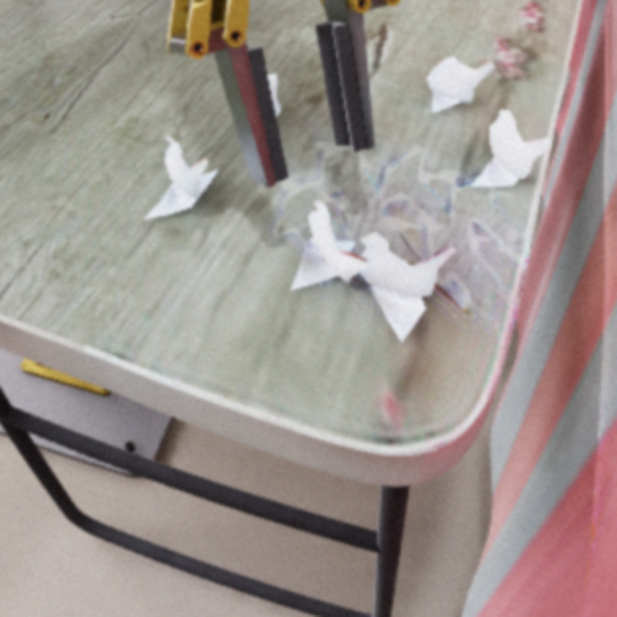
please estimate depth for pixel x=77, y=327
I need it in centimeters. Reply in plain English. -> 35.9 cm from the camera.
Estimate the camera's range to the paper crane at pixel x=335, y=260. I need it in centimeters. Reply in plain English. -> It's roughly 37.1 cm from the lens.
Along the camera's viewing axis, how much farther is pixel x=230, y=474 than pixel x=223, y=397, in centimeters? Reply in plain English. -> Close to 78.2 cm.
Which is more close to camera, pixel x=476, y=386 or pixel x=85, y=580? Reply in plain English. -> Looks like pixel x=476, y=386.
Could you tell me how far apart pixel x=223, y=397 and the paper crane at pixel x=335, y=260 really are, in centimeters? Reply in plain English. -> About 9.6 cm.
